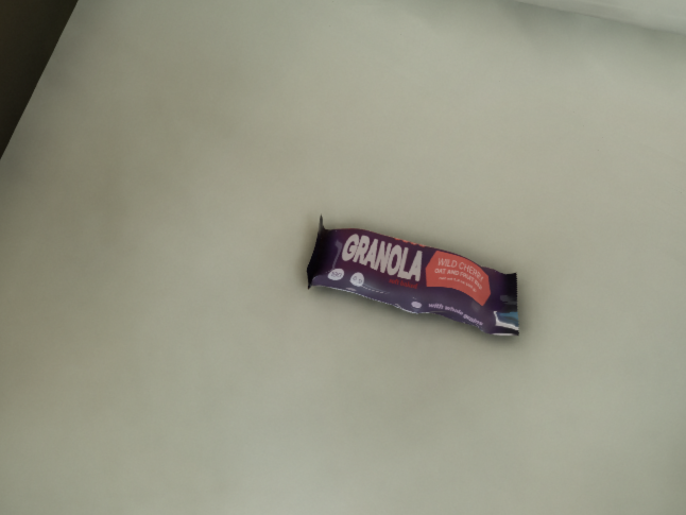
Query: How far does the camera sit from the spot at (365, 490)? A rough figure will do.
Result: The depth is 82 centimetres.
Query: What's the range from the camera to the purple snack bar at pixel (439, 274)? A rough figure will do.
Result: Roughly 86 centimetres from the viewpoint.
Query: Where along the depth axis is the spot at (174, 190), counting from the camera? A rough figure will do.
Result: It's roughly 92 centimetres from the lens.
